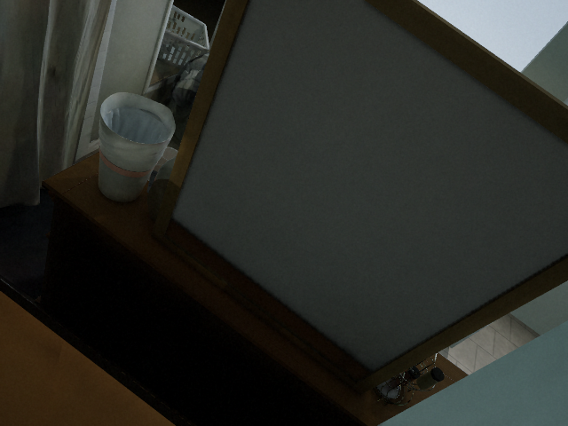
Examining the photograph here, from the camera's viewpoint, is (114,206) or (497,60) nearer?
(497,60)

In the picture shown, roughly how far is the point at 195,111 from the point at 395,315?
2.506 feet

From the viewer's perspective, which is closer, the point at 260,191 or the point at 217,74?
the point at 217,74

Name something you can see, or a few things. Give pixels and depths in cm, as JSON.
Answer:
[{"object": "white bin", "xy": [125, 186], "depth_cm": 147.8}]

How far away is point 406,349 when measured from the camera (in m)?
1.242

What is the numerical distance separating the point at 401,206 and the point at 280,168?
1.021ft

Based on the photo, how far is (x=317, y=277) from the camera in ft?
4.088

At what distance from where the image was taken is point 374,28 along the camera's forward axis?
2.603ft

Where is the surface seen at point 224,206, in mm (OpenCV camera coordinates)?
(-172, -19, 1258)

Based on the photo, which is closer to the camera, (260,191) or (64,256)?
(260,191)

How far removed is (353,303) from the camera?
1238 mm

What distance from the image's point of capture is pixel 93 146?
109.94 inches

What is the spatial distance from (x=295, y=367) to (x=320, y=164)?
749 mm

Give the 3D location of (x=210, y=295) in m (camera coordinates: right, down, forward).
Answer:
(-0.249, 0.279, 1.463)

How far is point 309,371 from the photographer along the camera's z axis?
1441 millimetres

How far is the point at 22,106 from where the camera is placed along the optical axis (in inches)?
70.44

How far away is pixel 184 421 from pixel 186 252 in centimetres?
90.4

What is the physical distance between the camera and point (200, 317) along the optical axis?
59.20 inches
